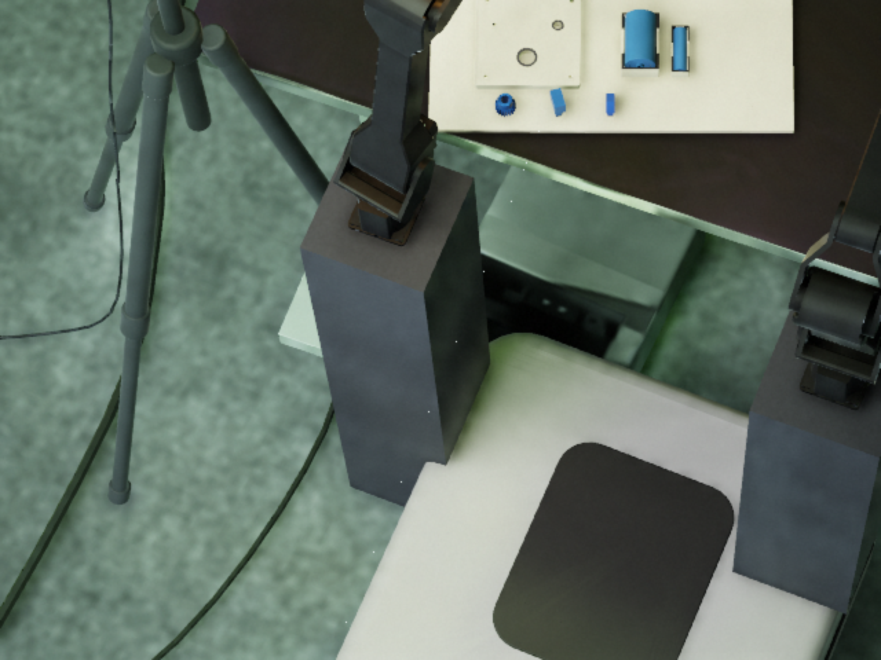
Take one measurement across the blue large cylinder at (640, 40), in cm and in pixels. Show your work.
Physical span ≈ 6.2 cm
Endpoints: (640, 9), (640, 67)
Span in pixels = 67 − 9 = 58 px
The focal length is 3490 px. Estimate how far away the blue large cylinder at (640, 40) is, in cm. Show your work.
Depth = focal length × physical span ÷ span in pixels = 3490 × 6.2 ÷ 58 = 373.1 cm
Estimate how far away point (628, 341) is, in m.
4.31
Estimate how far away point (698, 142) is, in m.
3.67
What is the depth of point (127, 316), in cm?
398.8
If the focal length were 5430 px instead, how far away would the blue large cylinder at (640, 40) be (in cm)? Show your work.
Depth = focal length × physical span ÷ span in pixels = 5430 × 6.2 ÷ 58 = 580.4 cm
